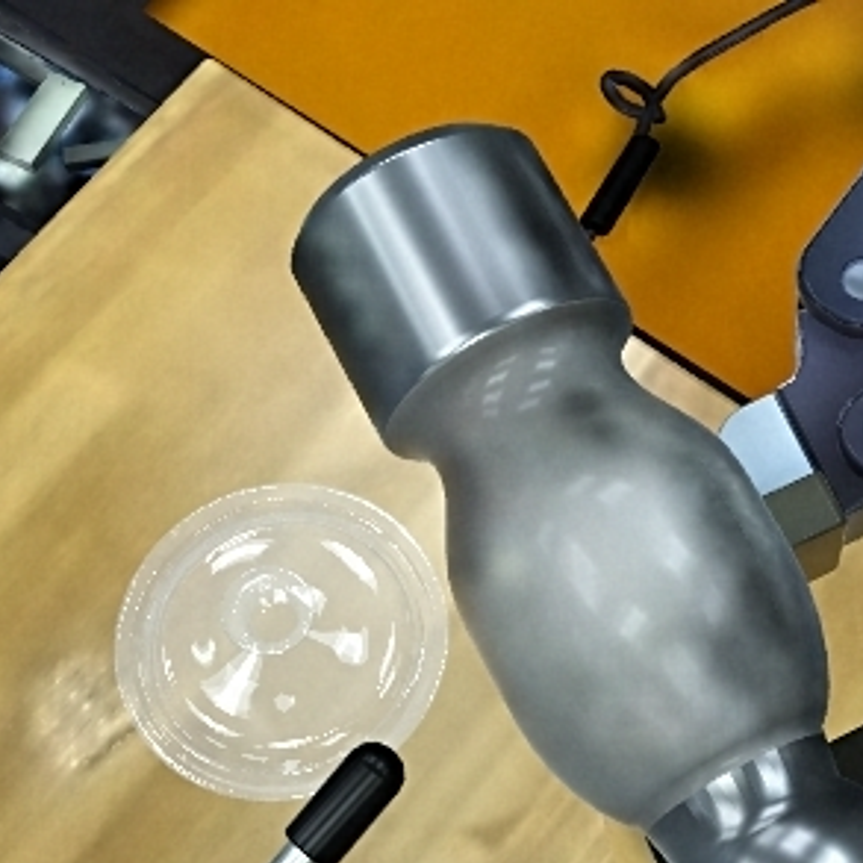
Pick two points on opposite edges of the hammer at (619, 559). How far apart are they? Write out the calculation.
Real span ≈ 2.8 cm
Endpoints: (468, 635), (756, 492)
Span in pixels = √((756 − 468)² + (635 − 492)²) = 322 px
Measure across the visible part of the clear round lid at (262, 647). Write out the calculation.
Real span ≈ 9.3 cm
Endpoints: (129, 721), (428, 556)
Span in pixels = √((428 − 129)² + (721 − 556)²) = 342 px
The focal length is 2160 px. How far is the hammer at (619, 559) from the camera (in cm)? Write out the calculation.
Distance = focal length × real span ÷ span in pixels = 2160 × 2.8 ÷ 322 = 18.8 cm
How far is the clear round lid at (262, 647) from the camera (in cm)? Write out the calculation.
Distance = focal length × real span ÷ span in pixels = 2160 × 9.3 ÷ 342 = 58.7 cm
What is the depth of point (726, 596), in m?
0.178
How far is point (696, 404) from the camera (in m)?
0.638
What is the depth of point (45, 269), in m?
0.661
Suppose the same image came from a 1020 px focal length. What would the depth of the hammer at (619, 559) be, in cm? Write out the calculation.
Distance = focal length × real span ÷ span in pixels = 1020 × 2.8 ÷ 322 = 8.9 cm
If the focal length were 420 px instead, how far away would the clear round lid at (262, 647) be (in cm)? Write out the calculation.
Distance = focal length × real span ÷ span in pixels = 420 × 9.3 ÷ 342 = 11.4 cm
